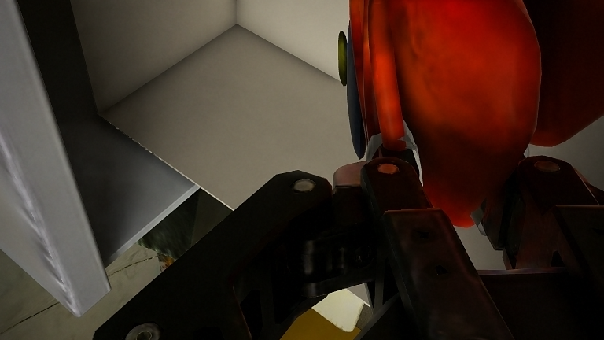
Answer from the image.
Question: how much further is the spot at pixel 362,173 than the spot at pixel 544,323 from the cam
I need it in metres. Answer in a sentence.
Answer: I'd say 0.04 m.

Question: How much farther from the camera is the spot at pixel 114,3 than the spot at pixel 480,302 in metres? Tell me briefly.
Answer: About 0.38 m further away.

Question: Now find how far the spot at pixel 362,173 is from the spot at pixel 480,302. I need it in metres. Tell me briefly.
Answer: Roughly 0.05 m in a straight line.

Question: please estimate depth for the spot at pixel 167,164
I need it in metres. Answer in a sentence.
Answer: The spot at pixel 167,164 sits about 0.48 m away.

